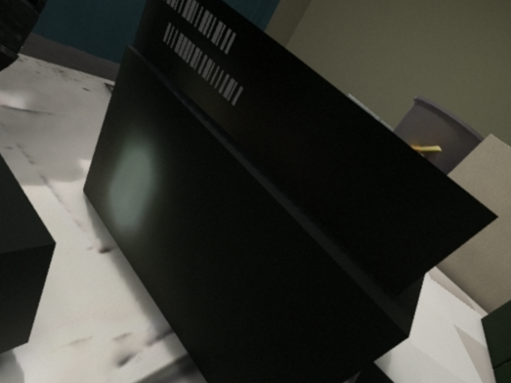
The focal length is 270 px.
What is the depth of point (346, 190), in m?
0.133
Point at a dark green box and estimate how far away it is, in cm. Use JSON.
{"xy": [505, 322], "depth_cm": 53.2}
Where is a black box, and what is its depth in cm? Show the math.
Position in the image: (166, 202)
Opposite edges: (124, 51), (349, 378)
Apparent size = sqrt((349 - 124)^2 + (378 - 51)^2) = 397 px
True size ≈ 23.9 cm
Distance = focal length * true size / apparent size = 270 * 23.9 / 397 = 16.3 cm
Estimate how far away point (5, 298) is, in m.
0.101
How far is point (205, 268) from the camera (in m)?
0.166
